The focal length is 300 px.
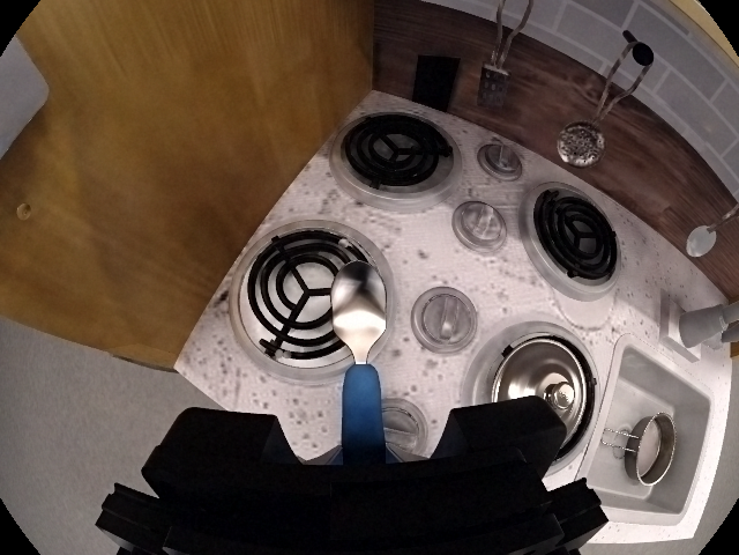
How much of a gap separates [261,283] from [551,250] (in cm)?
24.7

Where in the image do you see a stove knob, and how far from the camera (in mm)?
(445, 324), 203 mm

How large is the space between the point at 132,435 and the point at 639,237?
4.430ft

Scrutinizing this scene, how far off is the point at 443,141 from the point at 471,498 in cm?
29.8

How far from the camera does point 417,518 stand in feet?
0.090

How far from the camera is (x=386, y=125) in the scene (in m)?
0.281

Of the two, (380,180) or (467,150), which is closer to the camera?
(380,180)

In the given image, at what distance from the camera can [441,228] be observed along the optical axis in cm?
25.3

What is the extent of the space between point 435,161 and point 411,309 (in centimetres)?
14.0

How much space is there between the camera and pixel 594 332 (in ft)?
0.716

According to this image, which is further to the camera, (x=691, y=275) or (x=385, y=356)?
(x=691, y=275)

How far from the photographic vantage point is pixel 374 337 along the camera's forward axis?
0.499ft

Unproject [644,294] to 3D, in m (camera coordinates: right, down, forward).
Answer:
(0.312, 0.019, 0.232)

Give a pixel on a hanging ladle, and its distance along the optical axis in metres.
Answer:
(699, 241), 0.186 metres

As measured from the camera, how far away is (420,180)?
0.255 m

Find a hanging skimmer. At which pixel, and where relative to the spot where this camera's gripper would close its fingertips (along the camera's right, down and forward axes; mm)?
(583,126), offset (194, -226, 52)

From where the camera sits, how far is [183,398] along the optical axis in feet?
2.434

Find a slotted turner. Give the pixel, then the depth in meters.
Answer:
(498,69), 0.200 meters

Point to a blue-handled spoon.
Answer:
(359, 288)

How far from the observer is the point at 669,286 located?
236mm

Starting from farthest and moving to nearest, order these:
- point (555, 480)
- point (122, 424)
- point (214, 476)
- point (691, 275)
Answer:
point (122, 424) → point (691, 275) → point (555, 480) → point (214, 476)

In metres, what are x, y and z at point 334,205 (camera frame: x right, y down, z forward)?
(-0.032, -0.065, 0.261)
